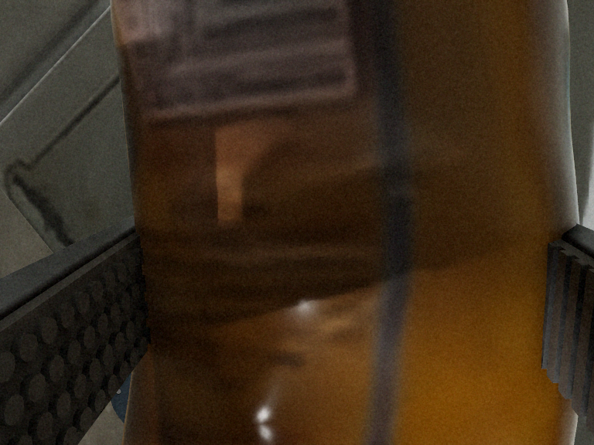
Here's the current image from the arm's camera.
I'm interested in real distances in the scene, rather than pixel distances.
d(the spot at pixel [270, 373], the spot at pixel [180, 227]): 2.7 cm.
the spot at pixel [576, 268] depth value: 6.4 cm.
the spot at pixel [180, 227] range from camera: 7.8 cm.
